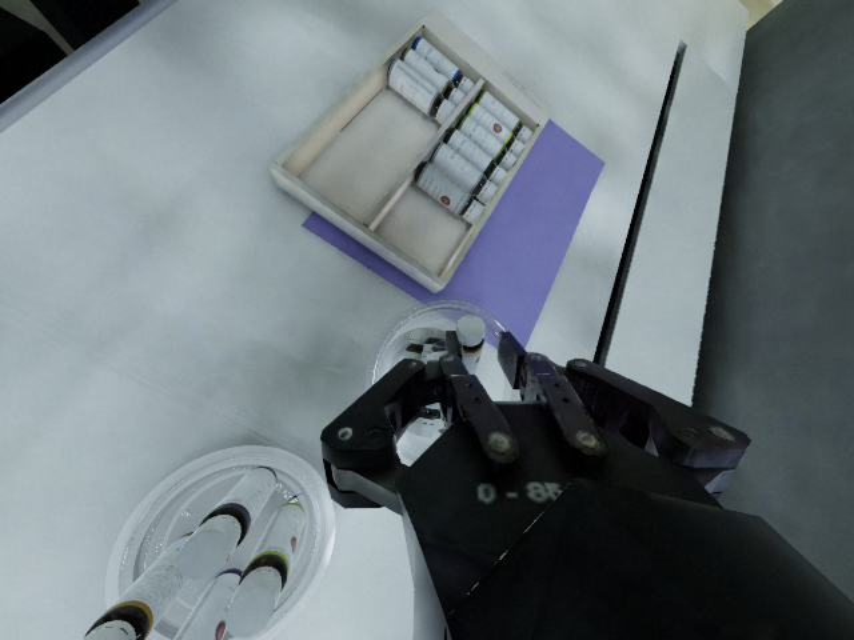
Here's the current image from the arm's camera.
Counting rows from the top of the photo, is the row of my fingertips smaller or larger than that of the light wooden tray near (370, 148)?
larger
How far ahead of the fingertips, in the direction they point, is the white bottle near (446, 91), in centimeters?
about 19.3 centimeters
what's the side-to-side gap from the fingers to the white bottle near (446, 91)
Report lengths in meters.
left by 0.012 meters
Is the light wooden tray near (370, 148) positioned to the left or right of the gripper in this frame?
left
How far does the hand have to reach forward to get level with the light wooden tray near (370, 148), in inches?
about 6.1 inches
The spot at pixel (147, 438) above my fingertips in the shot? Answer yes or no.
no
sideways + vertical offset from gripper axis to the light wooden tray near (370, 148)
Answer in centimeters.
left by 9.3 centimeters, up by 15.5 centimeters
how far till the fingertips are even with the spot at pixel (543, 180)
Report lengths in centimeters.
about 21.7 centimeters
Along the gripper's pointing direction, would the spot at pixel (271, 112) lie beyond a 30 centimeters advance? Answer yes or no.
no
